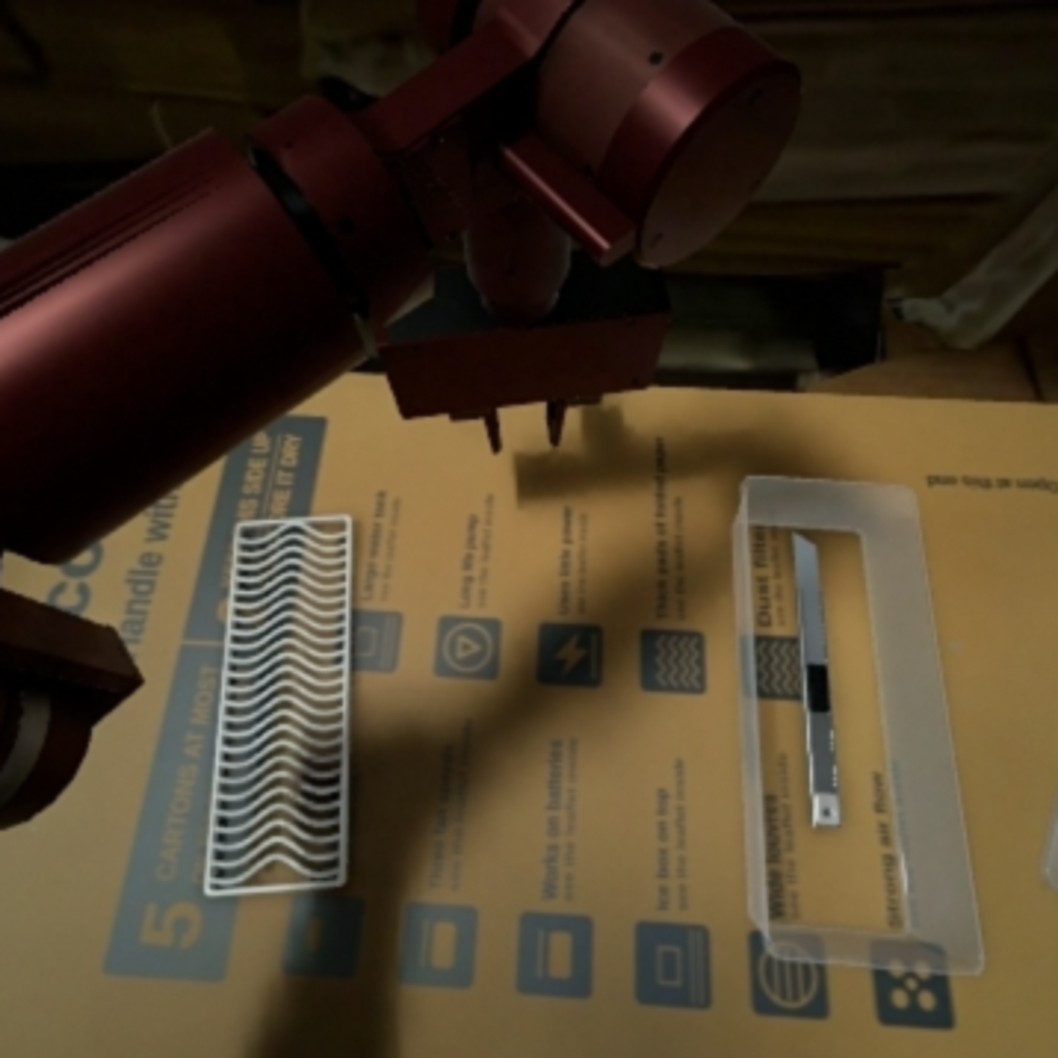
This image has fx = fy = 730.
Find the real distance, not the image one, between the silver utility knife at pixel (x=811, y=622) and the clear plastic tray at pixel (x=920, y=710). ~8.7 cm
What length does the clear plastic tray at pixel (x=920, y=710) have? ~29.2 cm
